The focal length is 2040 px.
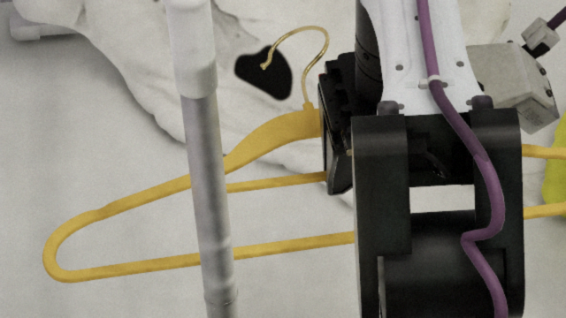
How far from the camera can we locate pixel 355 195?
1102 millimetres

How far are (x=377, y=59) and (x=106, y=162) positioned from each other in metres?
0.470

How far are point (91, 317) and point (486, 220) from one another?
605mm

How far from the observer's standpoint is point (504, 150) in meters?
1.096

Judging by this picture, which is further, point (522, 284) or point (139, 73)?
point (139, 73)

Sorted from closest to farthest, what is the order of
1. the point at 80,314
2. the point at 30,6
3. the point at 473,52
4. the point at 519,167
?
the point at 519,167, the point at 473,52, the point at 80,314, the point at 30,6

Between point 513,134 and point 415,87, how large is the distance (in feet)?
0.215

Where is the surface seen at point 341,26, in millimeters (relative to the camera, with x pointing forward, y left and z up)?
(1777, -51, 115)

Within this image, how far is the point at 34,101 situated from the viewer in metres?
1.816

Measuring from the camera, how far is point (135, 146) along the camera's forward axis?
69.84 inches

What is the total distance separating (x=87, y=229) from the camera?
1.709 m

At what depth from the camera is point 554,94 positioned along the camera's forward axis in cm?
180.2

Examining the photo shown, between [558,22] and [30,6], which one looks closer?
[558,22]

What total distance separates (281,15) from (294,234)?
0.199 metres

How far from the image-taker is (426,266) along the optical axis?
3.666 feet

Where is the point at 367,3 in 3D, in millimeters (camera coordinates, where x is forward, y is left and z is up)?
(1246, -52, 95)

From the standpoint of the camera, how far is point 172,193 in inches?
57.46
